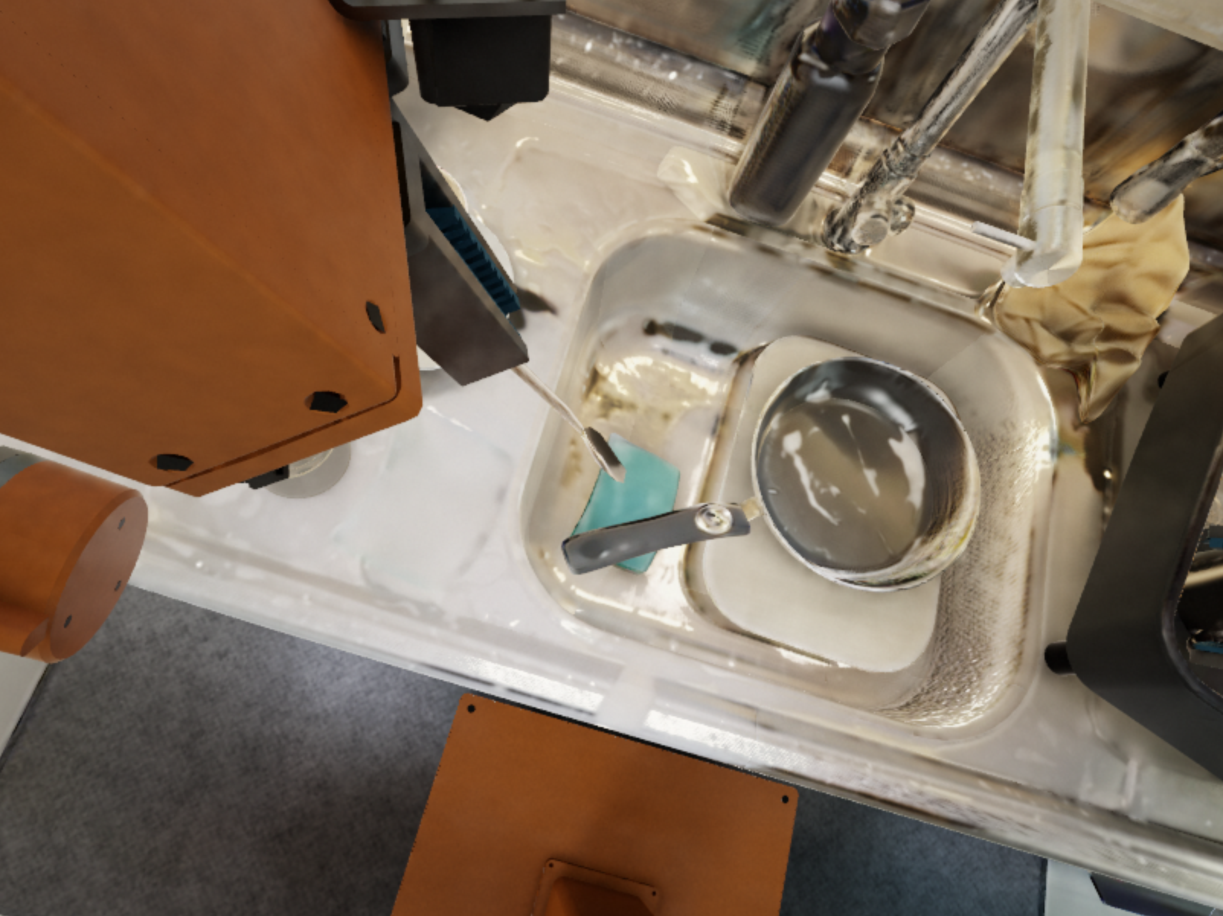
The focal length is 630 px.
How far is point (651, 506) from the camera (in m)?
0.582
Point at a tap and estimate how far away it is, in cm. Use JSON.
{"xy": [1049, 192], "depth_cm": 28.4}
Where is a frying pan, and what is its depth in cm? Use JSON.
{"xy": [850, 439], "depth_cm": 57.5}
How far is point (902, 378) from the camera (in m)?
0.560
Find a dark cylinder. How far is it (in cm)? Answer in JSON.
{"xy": [836, 84], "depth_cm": 41.4}
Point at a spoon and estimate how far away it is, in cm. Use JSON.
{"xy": [604, 456], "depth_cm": 29.5}
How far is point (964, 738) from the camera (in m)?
0.463
